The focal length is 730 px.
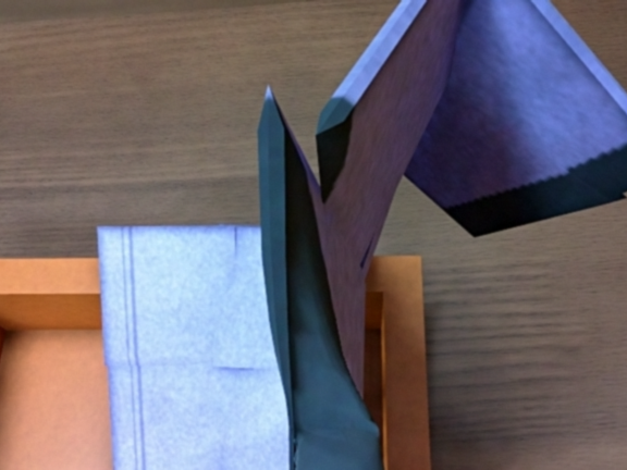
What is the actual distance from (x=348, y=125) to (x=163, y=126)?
1.493 ft

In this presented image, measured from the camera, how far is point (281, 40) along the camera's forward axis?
58.1 centimetres

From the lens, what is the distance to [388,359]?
1.290 ft

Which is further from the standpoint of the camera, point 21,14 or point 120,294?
point 21,14

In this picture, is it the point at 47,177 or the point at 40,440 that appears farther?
the point at 47,177

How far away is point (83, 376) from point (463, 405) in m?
0.240

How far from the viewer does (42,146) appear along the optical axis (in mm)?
553

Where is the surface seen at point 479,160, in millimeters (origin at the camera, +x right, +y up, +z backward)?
(53, 24, -233)

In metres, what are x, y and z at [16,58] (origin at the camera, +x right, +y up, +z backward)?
(-0.235, 0.140, -0.590)

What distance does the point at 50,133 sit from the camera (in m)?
0.557

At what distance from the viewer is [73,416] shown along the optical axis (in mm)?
460

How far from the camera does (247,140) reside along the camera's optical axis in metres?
0.543

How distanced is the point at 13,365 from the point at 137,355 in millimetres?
110

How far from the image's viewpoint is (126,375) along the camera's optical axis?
42.4 cm

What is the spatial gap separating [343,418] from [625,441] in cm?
40.0

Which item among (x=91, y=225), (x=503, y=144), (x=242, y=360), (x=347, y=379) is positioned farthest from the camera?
(x=91, y=225)

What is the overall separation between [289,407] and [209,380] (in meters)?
0.337

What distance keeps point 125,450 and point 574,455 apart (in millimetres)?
265

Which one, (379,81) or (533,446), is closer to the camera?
(379,81)

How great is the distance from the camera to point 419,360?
0.392m

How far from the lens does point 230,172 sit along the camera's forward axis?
0.533 metres

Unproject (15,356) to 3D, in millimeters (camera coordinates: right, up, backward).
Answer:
(-191, -78, -479)

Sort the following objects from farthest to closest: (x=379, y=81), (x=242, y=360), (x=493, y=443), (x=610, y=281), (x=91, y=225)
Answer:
(x=91, y=225), (x=610, y=281), (x=493, y=443), (x=242, y=360), (x=379, y=81)
